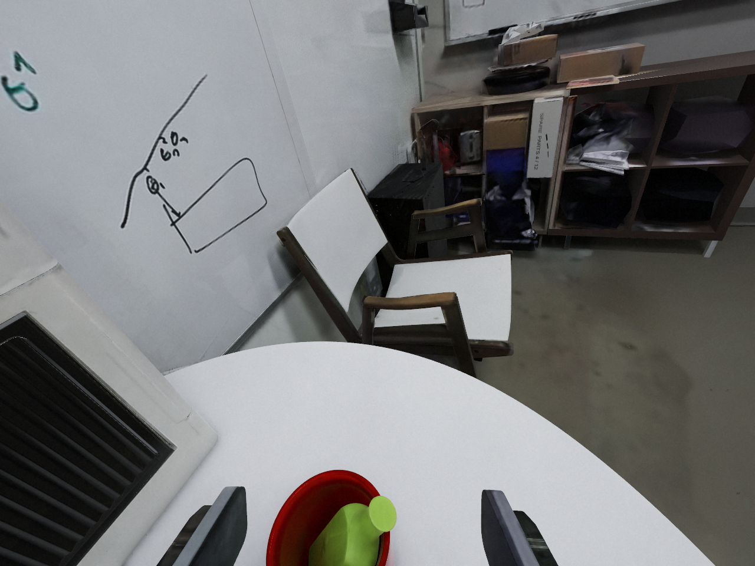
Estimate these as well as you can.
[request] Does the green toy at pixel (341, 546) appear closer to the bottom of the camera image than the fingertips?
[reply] yes
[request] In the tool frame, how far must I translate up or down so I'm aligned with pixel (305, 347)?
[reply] 68 millimetres down
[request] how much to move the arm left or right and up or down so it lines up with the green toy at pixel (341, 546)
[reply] 21 millimetres left, 123 millimetres down
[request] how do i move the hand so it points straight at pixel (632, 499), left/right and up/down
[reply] 236 millimetres right, 133 millimetres down
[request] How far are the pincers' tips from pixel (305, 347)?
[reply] 398 millimetres
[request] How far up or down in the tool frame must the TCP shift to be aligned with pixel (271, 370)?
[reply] 94 millimetres down
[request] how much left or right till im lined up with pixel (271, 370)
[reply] 155 millimetres left
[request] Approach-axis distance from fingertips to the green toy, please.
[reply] 91 millimetres
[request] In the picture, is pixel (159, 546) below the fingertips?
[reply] yes
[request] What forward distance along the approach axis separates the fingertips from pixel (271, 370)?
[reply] 347 millimetres
